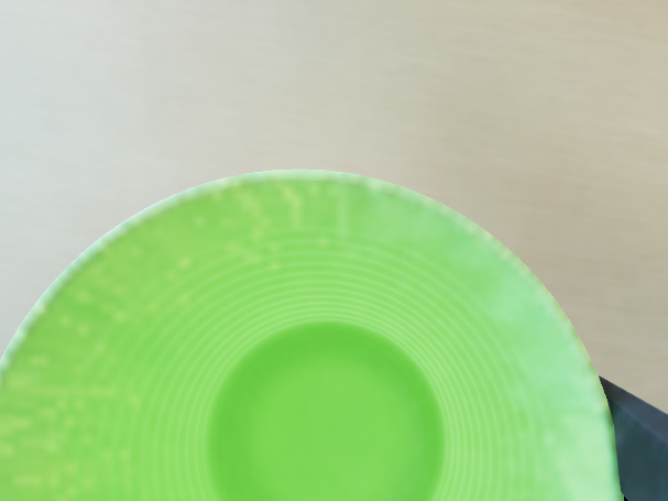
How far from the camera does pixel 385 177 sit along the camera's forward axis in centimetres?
34.9

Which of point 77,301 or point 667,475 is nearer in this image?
point 667,475

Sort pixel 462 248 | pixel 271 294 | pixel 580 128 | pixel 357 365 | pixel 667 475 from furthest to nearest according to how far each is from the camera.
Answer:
pixel 580 128 → pixel 357 365 → pixel 271 294 → pixel 462 248 → pixel 667 475

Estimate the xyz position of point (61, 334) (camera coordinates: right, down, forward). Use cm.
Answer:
(-3.6, 1.1, 8.9)

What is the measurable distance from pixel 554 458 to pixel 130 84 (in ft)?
1.082

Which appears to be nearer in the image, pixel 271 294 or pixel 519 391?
pixel 519 391

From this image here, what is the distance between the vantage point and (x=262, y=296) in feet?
0.421

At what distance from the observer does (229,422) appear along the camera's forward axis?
6.25 inches

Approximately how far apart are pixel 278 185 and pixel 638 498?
5.6 cm

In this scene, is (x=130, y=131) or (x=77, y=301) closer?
(x=77, y=301)

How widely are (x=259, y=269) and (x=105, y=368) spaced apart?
2.9 centimetres

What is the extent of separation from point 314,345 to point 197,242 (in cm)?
7.1

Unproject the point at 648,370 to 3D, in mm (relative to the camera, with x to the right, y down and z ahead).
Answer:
(154, 59, 323)

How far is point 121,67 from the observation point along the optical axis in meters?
0.368

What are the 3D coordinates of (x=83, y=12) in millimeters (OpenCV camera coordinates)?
(-138, -131, 376)

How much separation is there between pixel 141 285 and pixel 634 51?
0.345 m

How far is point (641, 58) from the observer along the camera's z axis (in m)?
0.360

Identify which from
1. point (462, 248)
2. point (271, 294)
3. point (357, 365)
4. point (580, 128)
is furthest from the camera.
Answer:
point (580, 128)

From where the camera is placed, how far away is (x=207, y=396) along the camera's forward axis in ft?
0.488

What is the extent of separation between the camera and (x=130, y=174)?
1.162 feet

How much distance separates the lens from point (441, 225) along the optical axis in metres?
0.086

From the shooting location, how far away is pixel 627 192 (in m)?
0.343

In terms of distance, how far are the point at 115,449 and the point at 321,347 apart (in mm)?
62
